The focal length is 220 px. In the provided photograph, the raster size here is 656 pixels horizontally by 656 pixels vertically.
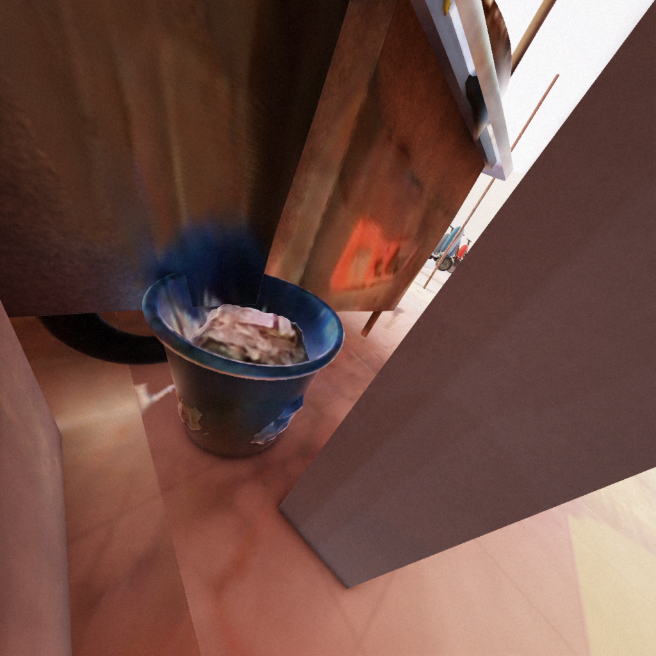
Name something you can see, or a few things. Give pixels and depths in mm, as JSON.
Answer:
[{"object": "blue waste bin", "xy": [226, 393], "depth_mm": 254}]

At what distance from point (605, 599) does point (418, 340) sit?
2.565 feet

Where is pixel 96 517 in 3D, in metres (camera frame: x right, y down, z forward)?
(-0.283, 0.233, 0.264)

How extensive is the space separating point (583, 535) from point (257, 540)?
810 millimetres

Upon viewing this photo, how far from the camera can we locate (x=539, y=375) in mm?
128

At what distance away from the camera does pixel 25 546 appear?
154 millimetres

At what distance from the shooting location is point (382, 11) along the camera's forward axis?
0.908ft

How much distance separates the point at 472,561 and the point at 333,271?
2.058 ft

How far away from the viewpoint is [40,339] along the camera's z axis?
397 mm

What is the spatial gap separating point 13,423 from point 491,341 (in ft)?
1.186

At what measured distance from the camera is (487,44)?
0.303 m

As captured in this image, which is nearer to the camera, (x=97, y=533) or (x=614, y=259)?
(x=614, y=259)

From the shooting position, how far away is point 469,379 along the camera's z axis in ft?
0.486

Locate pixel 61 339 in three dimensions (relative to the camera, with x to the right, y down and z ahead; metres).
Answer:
(-0.395, 0.018, 0.319)

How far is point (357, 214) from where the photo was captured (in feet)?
1.415

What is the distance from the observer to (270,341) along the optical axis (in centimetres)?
35.4

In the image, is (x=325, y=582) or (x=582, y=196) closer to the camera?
(x=582, y=196)

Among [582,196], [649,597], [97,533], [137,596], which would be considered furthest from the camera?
[649,597]
